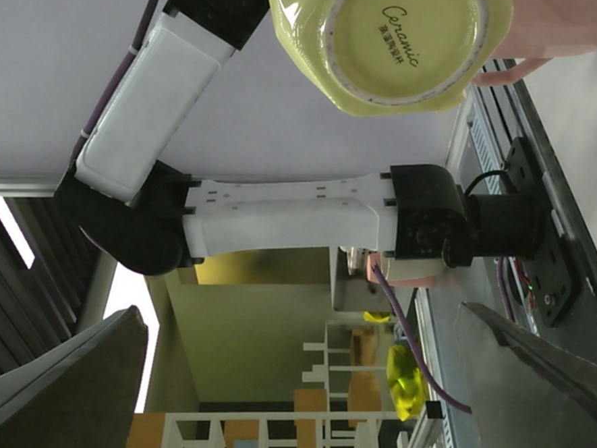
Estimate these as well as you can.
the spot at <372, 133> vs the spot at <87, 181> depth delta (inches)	15.7
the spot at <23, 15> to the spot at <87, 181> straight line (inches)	15.2
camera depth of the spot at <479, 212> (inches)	21.4
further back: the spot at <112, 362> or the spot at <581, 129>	spot at <581, 129>
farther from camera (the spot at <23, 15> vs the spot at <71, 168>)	spot at <23, 15>
